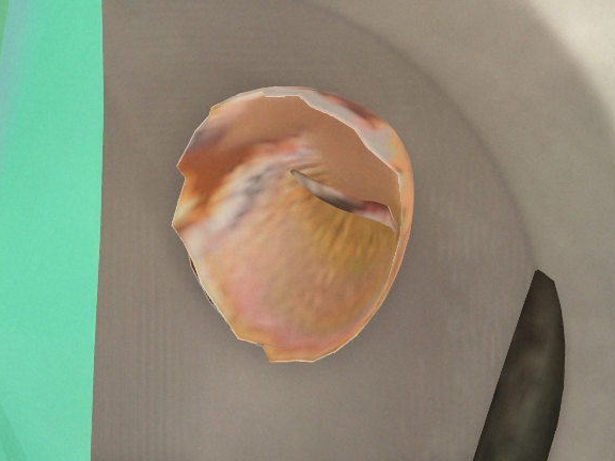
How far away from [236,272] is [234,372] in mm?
21

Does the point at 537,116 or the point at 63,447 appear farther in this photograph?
the point at 537,116

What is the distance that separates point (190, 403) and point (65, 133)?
11.7 cm

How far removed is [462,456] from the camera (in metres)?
0.286

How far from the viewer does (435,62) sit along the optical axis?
0.913 feet

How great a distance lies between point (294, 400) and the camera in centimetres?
28.4

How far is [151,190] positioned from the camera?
28.3cm

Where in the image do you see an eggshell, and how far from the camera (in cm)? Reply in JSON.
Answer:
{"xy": [242, 217], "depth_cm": 27.7}

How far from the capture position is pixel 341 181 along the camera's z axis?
28.1cm

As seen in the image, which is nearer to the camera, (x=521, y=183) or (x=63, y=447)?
(x=63, y=447)

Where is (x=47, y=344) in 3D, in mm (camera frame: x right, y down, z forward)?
(-29, 13, 169)

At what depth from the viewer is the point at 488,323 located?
0.287m

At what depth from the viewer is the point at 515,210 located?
0.287m

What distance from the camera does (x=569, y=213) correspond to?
0.878 ft

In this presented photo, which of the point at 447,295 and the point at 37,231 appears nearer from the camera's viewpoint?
the point at 37,231

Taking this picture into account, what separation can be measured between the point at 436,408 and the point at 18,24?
5.69 inches

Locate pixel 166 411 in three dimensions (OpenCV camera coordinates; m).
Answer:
(-0.026, 0.033, 0.282)
